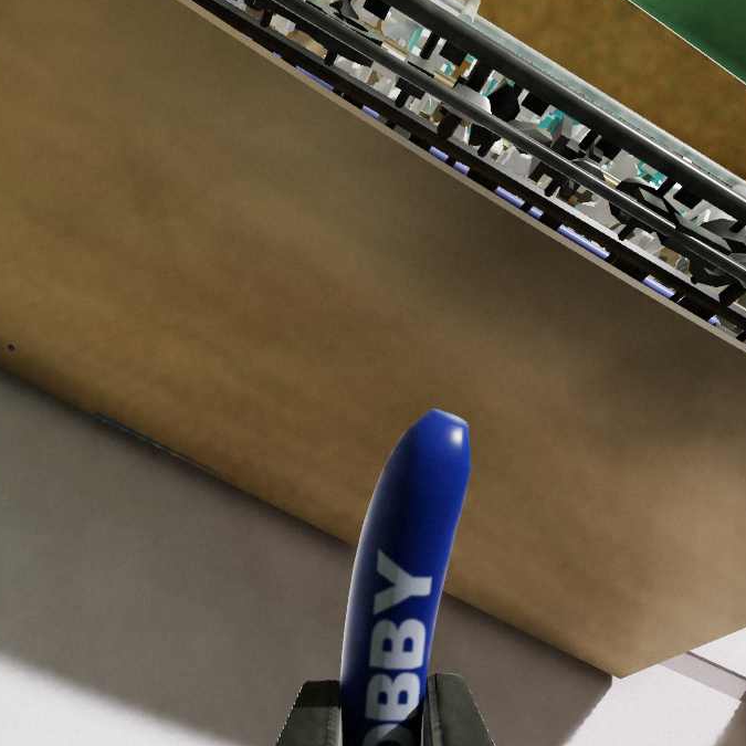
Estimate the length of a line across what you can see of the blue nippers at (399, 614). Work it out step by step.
True size ≈ 1.0 cm
Edge pixels: (347, 607), (436, 619)
Size in pixels = √((436 − 347)² + (619 − 607)²) = 90 px
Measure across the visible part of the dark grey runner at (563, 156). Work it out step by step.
True size ≈ 2.6 cm
Edge pixels: (532, 207), (596, 104)
Size in pixels = √((596 − 532)² + (207 − 104)²) = 121 px
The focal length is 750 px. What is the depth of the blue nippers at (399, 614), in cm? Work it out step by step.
Depth = focal length × true size ÷ size in pixels = 750 × 1.0 ÷ 90 = 8.3 cm
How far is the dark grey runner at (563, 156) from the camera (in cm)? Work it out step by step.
Depth = focal length × true size ÷ size in pixels = 750 × 2.6 ÷ 121 = 16.1 cm
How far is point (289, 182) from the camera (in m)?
0.172
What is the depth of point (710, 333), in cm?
17.0
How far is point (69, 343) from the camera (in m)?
0.242
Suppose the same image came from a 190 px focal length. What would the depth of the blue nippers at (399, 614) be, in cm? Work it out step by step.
Depth = focal length × true size ÷ size in pixels = 190 × 1.0 ÷ 90 = 2.1 cm
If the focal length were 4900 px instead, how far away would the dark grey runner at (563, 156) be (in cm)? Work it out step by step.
Depth = focal length × true size ÷ size in pixels = 4900 × 2.6 ÷ 121 = 105.3 cm
